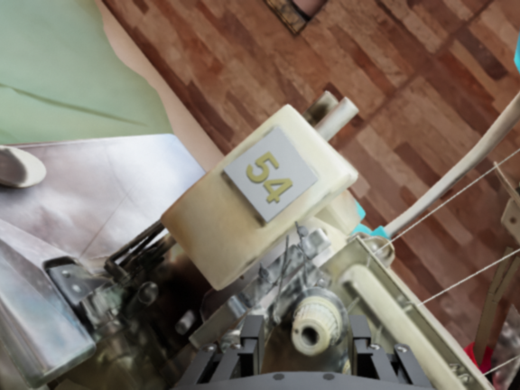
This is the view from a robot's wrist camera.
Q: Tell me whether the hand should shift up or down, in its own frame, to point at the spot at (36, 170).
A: Up
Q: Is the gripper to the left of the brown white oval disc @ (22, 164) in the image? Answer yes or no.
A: No
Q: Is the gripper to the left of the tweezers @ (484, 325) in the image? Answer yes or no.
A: Yes
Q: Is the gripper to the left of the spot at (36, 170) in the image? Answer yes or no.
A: No
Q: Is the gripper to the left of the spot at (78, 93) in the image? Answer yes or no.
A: No
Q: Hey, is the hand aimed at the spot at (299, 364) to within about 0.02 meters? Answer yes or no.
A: No
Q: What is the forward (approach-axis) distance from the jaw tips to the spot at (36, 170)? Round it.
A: 8 centimeters
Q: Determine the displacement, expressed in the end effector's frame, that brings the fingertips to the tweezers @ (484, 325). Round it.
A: Right by 18 centimeters, then down by 13 centimeters, then forward by 29 centimeters
